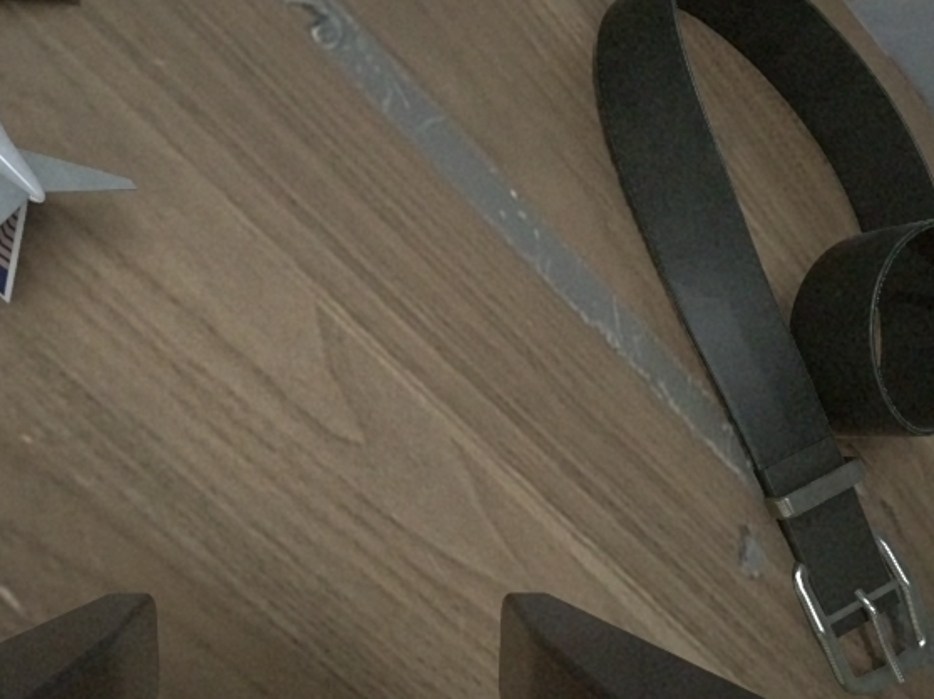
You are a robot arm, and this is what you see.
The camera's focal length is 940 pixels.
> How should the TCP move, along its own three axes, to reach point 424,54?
2.7 cm right; 8.6 cm up; 24.7 cm forward
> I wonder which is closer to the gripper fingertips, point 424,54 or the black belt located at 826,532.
point 424,54
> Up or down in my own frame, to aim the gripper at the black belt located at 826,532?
down
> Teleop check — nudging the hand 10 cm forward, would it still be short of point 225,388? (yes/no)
yes
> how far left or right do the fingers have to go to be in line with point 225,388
3.0 cm left
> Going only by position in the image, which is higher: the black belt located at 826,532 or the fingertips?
the black belt located at 826,532
